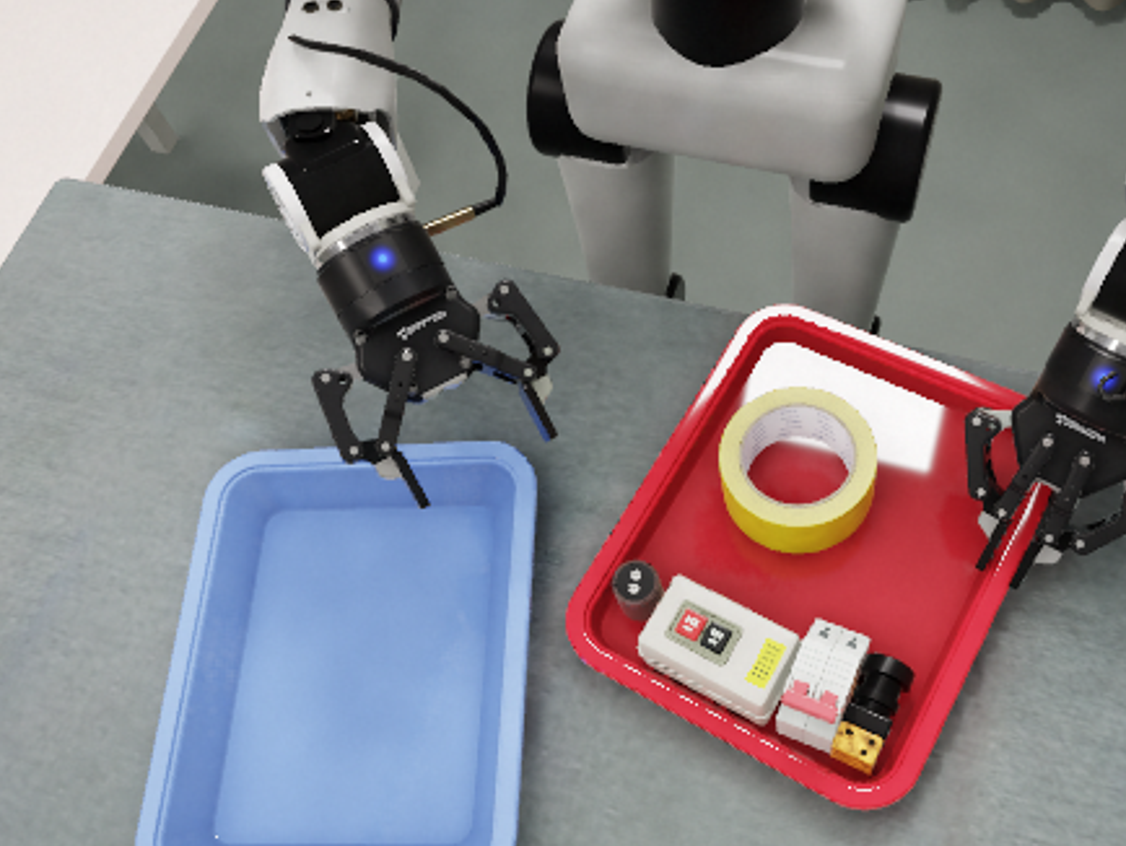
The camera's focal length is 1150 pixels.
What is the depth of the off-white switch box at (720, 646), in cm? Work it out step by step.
Physical size ≈ 6.2 cm
Edge pixels: (697, 689), (742, 607)
Size in the image = √((742 - 697)² + (689 - 607)²) = 94 px
Depth = focal length · physical size / size in the image = 1150 · 6.2 / 94 = 75.9 cm
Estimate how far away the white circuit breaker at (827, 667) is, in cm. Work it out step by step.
Physical size ≈ 7.9 cm
Edge pixels: (799, 740), (843, 628)
Size in the image = √((843 - 799)² + (740 - 628)²) = 120 px
Depth = focal length · physical size / size in the image = 1150 · 7.9 / 120 = 75.7 cm
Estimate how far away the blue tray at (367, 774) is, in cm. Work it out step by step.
Physical size ≈ 25.6 cm
Edge pixels: (171, 661), (526, 681)
Size in the image = √((526 - 171)² + (681 - 661)²) = 356 px
Depth = focal length · physical size / size in the image = 1150 · 25.6 / 356 = 82.7 cm
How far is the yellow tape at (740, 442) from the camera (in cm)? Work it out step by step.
Physical size ≈ 11.8 cm
Edge pixels: (797, 386), (797, 552)
Size in the image = 552 - 386 = 166 px
Depth = focal length · physical size / size in the image = 1150 · 11.8 / 166 = 81.7 cm
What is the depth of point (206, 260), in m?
1.024
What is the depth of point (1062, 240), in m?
1.800
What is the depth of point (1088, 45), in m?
1.968
